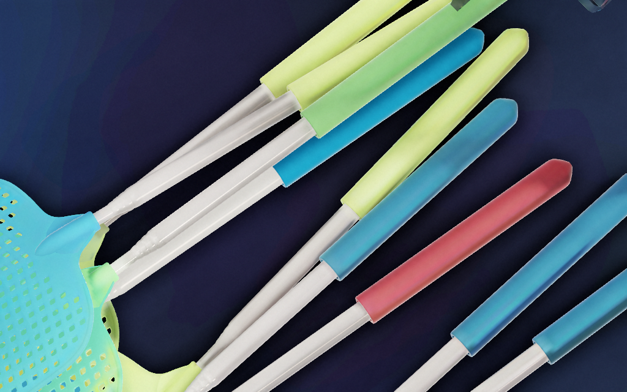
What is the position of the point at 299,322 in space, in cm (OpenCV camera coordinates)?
(-0.5, 4.7, 88.6)

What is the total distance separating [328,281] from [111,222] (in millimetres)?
84

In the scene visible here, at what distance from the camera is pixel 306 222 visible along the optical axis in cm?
89.1

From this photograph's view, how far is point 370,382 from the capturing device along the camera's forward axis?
0.882 m

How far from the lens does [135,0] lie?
905 mm

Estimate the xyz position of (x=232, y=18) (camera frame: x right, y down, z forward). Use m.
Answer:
(-0.031, -0.068, 0.904)

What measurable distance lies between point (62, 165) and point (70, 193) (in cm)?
1.1

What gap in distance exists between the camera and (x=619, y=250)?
0.890 m

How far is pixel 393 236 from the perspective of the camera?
0.891m

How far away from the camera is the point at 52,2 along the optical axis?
2.967 feet

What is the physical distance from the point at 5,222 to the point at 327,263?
0.119m

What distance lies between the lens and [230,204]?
0.877 metres

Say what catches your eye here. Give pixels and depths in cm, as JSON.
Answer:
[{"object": "green-handled swatter", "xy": [379, 72], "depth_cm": 87.5}, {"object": "red-handled swatter", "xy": [457, 245], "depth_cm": 87.6}, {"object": "blue headed yellow swatter", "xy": [39, 240], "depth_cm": 86.8}]

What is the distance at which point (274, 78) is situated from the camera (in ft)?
2.912

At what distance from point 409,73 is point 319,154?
0.151 ft
